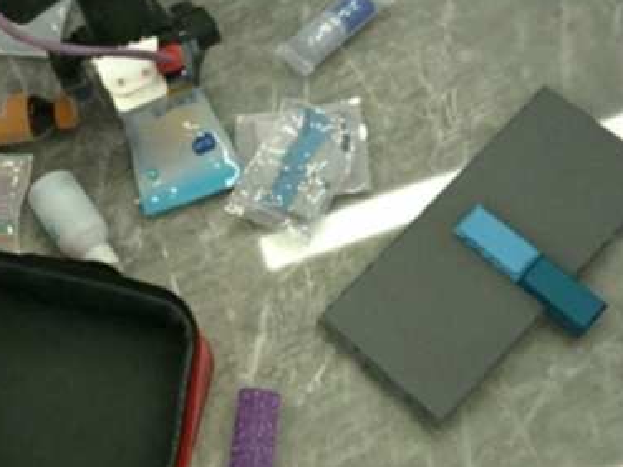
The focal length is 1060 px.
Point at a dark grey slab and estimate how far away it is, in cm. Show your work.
Location: (554, 163)
Edges: (377, 375), (606, 129)
Span in pixels = sqrt((606 - 377)^2 + (375 - 129)^2) = 336 px
Real span ≈ 28.8 cm
Distance = focal length * real span / span in pixels = 1060 * 28.8 / 336 = 90.9 cm
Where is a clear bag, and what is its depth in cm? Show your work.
Location: (323, 138)
Edges: (266, 225), (329, 111)
Span in pixels = sqrt((329 - 266)^2 + (225 - 111)^2) = 130 px
Real span ≈ 11.7 cm
Distance = focal length * real span / span in pixels = 1060 * 11.7 / 130 = 95.4 cm
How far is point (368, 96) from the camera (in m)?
0.965
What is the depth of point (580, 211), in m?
0.870
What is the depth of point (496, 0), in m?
0.986
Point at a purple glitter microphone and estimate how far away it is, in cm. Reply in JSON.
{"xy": [259, 423], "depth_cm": 82.8}
